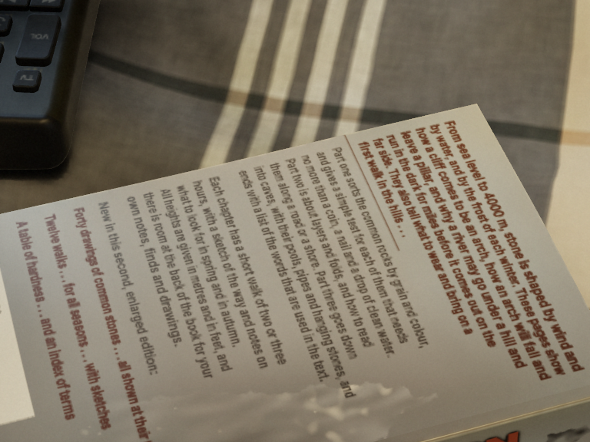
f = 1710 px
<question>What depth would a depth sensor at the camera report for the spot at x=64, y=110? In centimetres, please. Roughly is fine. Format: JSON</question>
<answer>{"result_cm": 49}</answer>
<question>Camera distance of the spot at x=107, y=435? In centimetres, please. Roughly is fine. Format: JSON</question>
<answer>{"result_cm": 40}</answer>
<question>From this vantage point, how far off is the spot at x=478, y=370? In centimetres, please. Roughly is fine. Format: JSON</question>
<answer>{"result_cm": 41}</answer>
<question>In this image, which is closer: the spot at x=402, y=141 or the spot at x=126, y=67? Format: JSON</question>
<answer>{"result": "spot at x=402, y=141"}</answer>
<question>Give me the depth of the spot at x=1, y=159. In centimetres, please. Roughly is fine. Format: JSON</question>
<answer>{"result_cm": 50}</answer>
